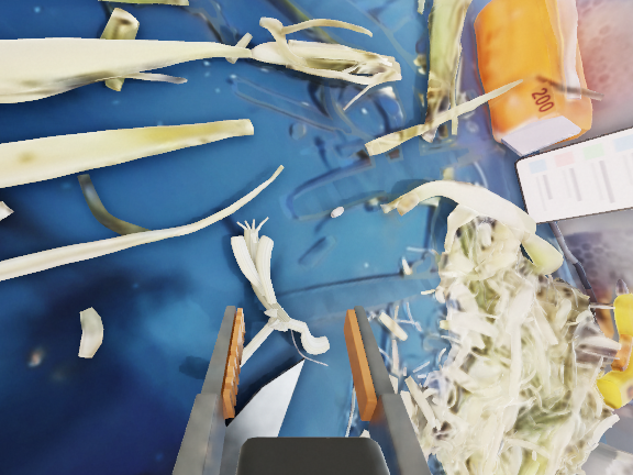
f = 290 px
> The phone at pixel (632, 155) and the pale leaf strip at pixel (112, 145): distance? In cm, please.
45.4 cm
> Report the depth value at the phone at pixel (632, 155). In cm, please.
32.5 cm
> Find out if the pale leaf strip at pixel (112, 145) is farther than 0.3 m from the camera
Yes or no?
no
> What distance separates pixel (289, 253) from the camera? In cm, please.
20.8 cm
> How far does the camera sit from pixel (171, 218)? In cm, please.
16.9 cm
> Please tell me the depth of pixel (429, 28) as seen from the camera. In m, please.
0.326 m
